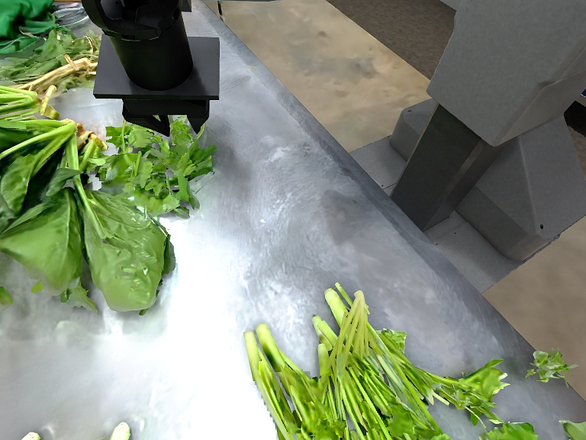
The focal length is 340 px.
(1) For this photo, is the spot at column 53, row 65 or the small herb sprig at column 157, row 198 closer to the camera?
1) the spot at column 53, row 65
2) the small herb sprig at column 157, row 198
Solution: 2)
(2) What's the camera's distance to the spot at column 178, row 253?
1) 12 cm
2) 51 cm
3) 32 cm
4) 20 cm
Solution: 3)
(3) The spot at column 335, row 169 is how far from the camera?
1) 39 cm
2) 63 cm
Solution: 1)
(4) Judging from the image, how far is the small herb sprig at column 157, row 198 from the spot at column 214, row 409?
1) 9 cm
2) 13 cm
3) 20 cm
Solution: 3)
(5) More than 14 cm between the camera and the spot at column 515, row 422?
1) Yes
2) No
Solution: 1)
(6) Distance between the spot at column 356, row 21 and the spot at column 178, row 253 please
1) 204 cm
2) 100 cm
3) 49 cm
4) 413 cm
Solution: 1)
